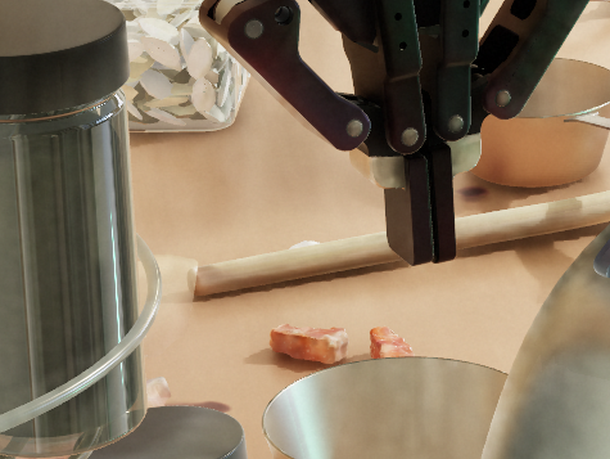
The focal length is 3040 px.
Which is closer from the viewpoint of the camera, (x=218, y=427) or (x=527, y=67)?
(x=218, y=427)

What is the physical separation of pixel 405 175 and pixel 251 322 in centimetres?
14.7

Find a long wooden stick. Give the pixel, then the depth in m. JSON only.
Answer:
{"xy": [326, 262], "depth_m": 1.100}

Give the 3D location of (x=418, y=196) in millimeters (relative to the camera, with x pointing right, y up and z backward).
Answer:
(35, 10, -941)

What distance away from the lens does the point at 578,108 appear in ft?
3.985

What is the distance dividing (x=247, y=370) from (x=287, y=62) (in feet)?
0.525

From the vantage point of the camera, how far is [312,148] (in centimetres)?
123.0

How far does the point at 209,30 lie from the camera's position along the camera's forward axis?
913 millimetres

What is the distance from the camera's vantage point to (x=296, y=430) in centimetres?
91.8

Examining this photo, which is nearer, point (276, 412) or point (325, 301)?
point (276, 412)

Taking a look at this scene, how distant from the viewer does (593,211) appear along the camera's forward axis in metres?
1.128

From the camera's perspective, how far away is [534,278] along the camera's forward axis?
1096 millimetres

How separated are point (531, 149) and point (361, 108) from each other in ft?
0.815

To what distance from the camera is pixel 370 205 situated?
1169 mm

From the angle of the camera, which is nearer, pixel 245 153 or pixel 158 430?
pixel 158 430

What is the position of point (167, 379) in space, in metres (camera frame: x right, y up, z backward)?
(-0.046, -0.051, -1.028)

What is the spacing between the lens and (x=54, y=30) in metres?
0.622

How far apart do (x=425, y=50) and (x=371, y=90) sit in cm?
2.1
